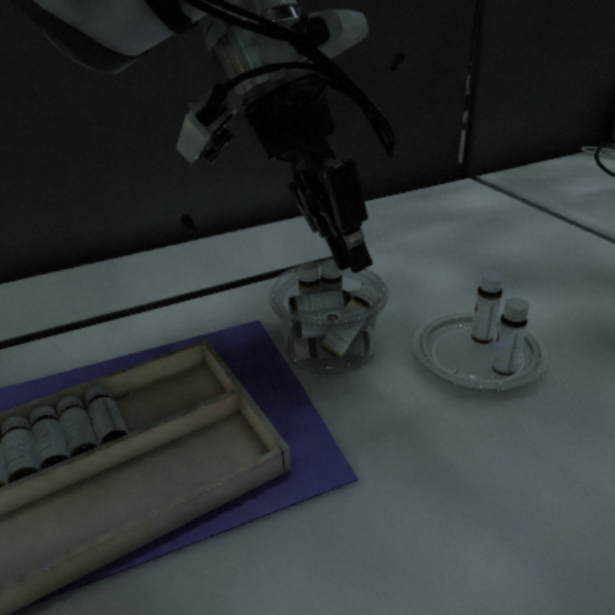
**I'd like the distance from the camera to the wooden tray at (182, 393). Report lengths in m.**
roughly 0.512 m

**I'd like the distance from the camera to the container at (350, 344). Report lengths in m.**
roughly 0.508 m

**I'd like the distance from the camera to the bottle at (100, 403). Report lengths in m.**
roughly 0.470 m

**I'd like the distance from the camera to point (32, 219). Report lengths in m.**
roughly 0.738 m

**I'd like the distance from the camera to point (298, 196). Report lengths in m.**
roughly 0.544 m

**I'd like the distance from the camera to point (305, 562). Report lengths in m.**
roughly 0.359 m

